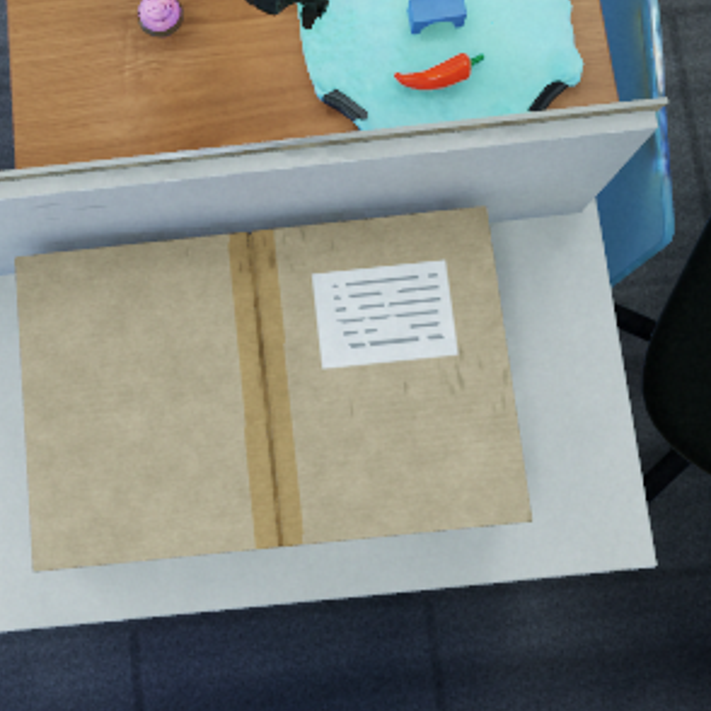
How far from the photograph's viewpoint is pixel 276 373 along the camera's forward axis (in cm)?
101.0

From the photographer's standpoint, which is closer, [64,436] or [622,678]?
[64,436]

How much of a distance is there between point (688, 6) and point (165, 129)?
1225 millimetres

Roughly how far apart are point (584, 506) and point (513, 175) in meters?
0.383

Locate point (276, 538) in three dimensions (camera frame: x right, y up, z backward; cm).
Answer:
(-7.9, -18.2, -98.3)

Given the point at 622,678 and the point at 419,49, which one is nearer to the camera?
the point at 419,49

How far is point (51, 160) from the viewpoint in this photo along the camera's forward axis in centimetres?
106.1

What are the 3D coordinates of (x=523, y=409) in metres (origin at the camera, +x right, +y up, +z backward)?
(0.190, -0.062, -1.156)

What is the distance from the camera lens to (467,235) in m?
1.045

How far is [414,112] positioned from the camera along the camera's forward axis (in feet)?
3.574

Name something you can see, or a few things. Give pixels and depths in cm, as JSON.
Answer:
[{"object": "red chili pepper", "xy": [448, 71], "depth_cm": 107.0}, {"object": "blue arch block", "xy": [446, 10], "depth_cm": 107.9}, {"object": "shipping box", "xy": [235, 451], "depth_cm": 99.5}]

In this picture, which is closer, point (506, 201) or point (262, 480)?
point (262, 480)

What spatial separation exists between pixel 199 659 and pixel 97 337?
0.832 meters

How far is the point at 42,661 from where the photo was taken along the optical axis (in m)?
1.632

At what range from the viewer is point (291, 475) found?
0.994 meters

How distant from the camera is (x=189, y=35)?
1094mm

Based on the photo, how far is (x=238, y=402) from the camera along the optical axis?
3.291 ft
